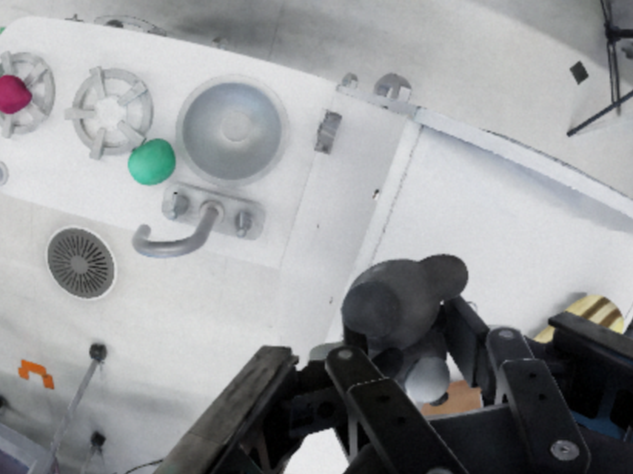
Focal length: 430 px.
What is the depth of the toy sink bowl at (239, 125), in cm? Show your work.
Real span ≈ 16.5 cm
Opposite edges: (175, 131), (289, 131)
Span in pixels = 289 - 175 = 114 px
Distance = focal length · real span / span in pixels = 430 · 16.5 / 114 = 62.2 cm
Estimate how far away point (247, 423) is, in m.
0.092
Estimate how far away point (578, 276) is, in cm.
27.7
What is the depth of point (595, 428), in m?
0.102
